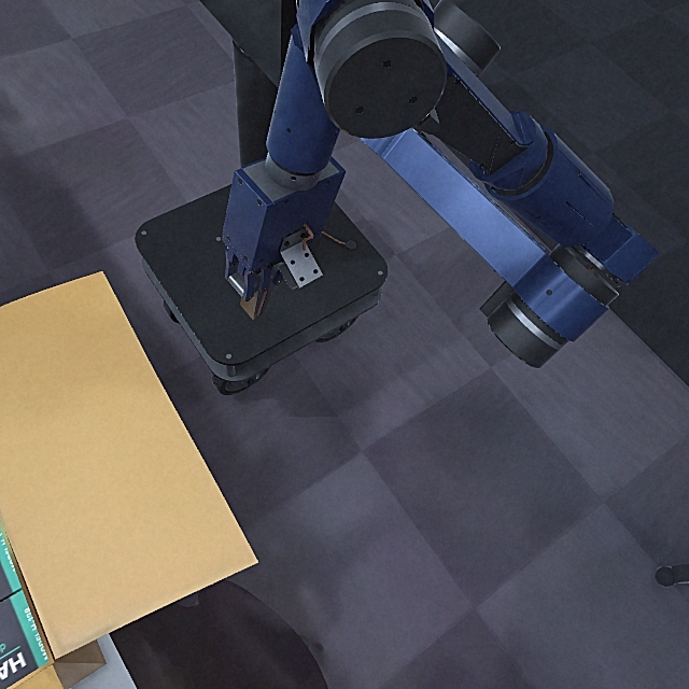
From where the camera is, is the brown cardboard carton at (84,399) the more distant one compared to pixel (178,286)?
No
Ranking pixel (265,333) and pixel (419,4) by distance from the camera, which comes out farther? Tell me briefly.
Between pixel (419,4) and pixel (265,333), the one that lies farther from the camera is pixel (265,333).
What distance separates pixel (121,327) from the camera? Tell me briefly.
Measured from the camera, pixel (121,327) is 30.4in away.
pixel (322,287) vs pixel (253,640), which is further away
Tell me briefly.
Ranking pixel (322,287) and pixel (253,640) by depth, the farther comes out as pixel (322,287).
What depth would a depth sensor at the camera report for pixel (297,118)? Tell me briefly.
Measured from the camera, pixel (297,118) is 15.5in away.
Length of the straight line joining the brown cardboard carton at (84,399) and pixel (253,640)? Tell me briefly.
Straight-line distance, the brown cardboard carton at (84,399) to pixel (253,640): 23.5in.
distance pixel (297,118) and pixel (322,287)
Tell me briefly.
Measured point to point, pixel (297,118) and pixel (322,287) are 44.5in apart.
